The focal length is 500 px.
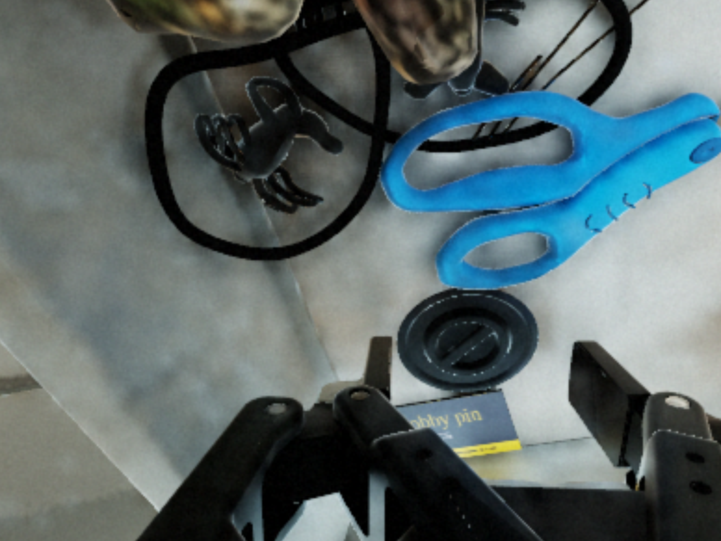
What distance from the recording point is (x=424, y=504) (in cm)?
7.6

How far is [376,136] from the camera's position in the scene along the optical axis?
0.131m

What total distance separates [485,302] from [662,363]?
75mm

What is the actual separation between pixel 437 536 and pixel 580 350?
0.097m

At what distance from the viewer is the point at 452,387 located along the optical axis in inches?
7.48

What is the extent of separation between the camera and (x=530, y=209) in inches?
5.67

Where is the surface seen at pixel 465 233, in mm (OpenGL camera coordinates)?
(32, 11, -146)

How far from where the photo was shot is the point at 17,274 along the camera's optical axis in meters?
0.090

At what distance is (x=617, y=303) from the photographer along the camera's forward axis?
0.166 meters

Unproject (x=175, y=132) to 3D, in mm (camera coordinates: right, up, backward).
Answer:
(-45, 34, -129)

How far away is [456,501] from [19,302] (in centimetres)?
8.3

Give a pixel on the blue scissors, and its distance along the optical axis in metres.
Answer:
(603,160), 0.130 metres

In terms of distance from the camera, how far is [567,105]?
0.122m

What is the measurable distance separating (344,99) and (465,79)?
33 mm

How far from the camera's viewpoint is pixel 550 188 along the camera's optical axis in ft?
0.444

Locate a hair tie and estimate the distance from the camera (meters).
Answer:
(272,49), 0.115 meters
